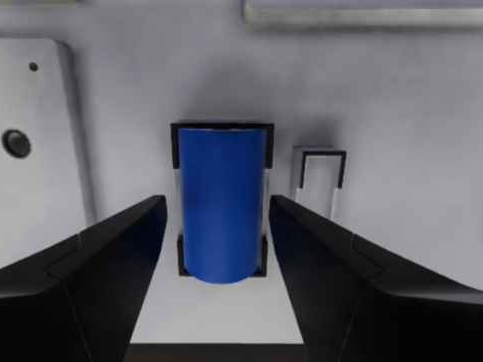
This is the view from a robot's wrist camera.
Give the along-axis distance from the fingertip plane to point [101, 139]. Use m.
0.028 meters
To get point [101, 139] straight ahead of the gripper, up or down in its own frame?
up
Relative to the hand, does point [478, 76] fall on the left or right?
right
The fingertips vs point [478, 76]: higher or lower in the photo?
lower
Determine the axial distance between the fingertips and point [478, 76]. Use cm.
3.1 centimeters
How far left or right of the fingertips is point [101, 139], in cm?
left: 5.4 centimeters
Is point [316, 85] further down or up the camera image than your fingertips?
up
